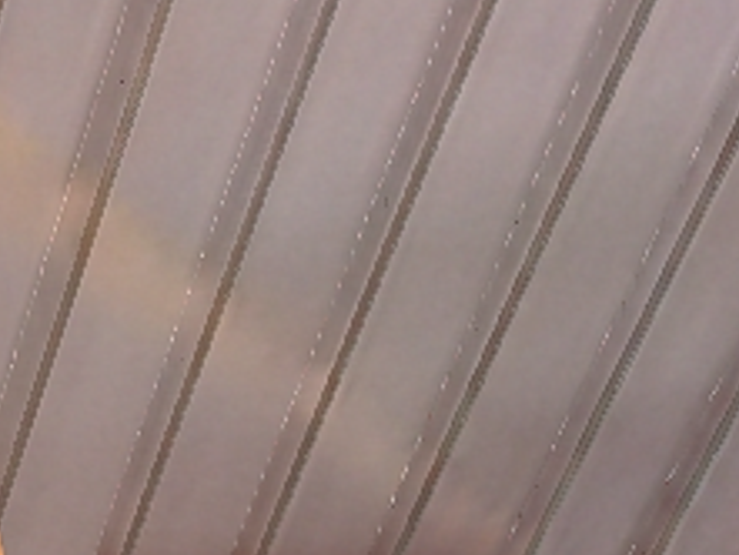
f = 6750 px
Taking depth into account, the spot at (326,215) and the spot at (563,259) are 13 centimeters apart.
Taking depth into account, the spot at (212,289) and the spot at (105,439) are 12 centimeters apart.
Taking depth into account, the spot at (145,389) and the spot at (663,108) are 27 centimeters apart.
The spot at (563,259) appears at a camera distance of 278 centimeters.
The spot at (145,389) lies at roughly 280 centimeters from the camera.
